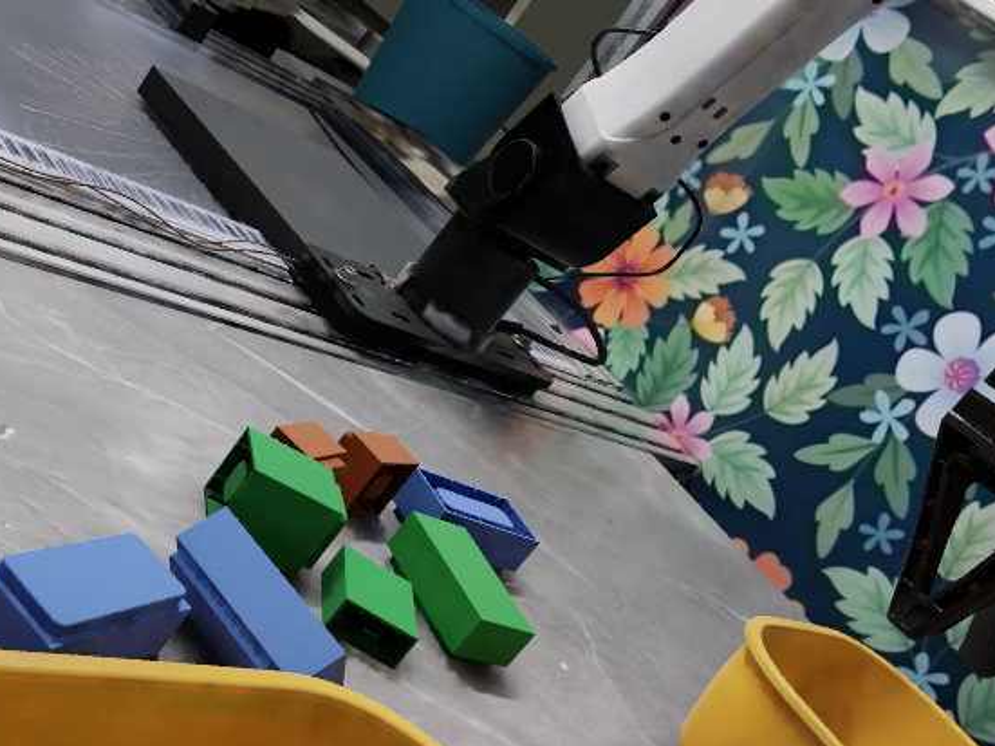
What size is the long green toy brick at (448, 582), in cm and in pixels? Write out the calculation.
True span ≈ 7.2 cm
Endpoints: (406, 518), (505, 666)
Span in pixels = √((505 − 406)² + (666 − 518)²) = 178 px
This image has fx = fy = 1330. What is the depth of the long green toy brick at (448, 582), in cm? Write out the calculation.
Depth = focal length × true span / span in pixels = 1330 × 7.2 / 178 = 53.8 cm
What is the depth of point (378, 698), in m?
0.461
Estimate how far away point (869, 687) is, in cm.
63.6
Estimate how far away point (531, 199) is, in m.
0.732
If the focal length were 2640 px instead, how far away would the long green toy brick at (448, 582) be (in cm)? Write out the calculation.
Depth = focal length × true span / span in pixels = 2640 × 7.2 / 178 = 106.8 cm
